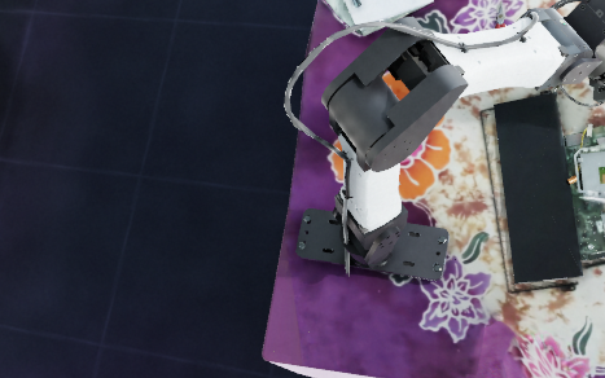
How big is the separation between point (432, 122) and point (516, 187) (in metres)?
0.403

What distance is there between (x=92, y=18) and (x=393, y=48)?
165.2cm

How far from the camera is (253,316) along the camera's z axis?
2.122 metres

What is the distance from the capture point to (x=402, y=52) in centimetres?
93.3

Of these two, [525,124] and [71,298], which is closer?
[525,124]

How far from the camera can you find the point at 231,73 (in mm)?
2306

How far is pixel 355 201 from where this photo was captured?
1126 millimetres

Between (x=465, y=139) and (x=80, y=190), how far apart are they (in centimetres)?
121.6

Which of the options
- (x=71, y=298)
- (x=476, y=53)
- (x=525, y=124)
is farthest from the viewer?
(x=71, y=298)

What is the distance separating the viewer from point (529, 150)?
4.343 ft

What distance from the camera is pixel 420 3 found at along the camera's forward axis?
55.37 inches

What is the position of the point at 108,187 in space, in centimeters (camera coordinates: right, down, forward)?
(-46.4, -0.5, 229.3)

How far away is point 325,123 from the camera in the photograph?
140.9 cm

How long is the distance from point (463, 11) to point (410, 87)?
1.618ft

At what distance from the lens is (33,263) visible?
227.9 centimetres

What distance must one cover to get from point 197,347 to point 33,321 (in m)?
0.415

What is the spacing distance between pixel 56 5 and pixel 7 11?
14.4cm

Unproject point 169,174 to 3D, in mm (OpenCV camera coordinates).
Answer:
(-314, -35, 2266)

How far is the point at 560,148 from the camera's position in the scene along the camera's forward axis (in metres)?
1.316

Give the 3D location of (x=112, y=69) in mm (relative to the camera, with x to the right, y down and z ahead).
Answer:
(-473, -298, 2384)

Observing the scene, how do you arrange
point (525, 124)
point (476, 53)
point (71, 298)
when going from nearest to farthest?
point (476, 53) → point (525, 124) → point (71, 298)
